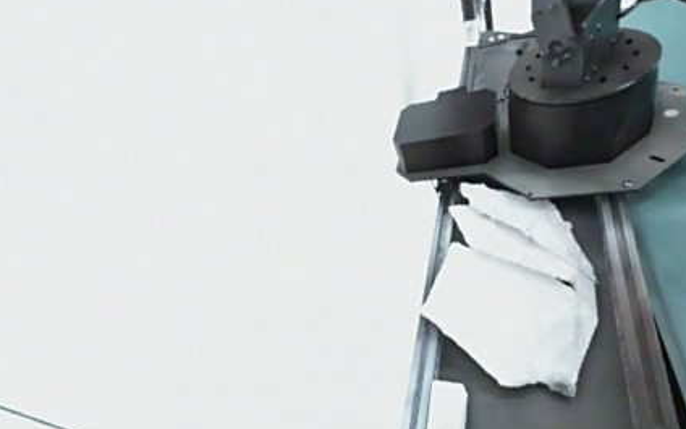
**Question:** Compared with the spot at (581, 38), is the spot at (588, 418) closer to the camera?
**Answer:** yes

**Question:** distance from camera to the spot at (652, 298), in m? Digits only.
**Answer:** 0.300

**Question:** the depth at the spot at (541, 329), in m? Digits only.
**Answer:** 0.318

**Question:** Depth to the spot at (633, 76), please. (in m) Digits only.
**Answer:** 0.342

